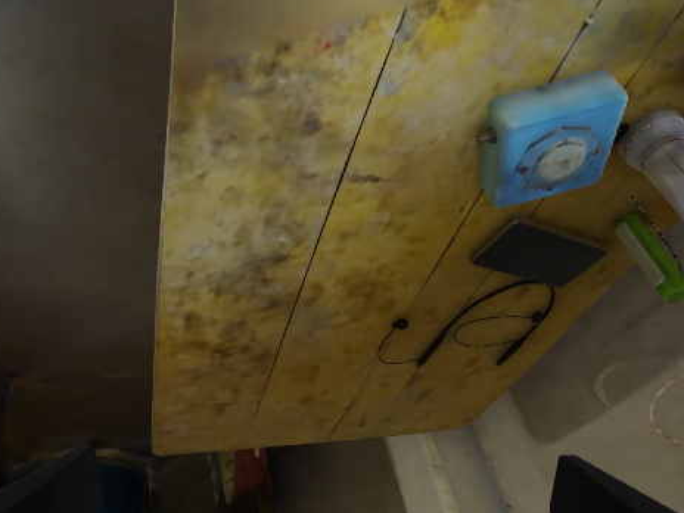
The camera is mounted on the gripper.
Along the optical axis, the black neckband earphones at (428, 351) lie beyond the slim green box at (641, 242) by 16.5 centimeters.
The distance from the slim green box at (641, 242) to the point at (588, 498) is 60.2 centimeters.
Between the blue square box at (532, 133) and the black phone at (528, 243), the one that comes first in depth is the blue square box.
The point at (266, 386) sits 78.5 centimeters from the camera.
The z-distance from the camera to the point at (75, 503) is 9.9 centimeters.
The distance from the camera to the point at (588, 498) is 9.8 centimeters.
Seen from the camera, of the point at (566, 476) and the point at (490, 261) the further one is the point at (490, 261).
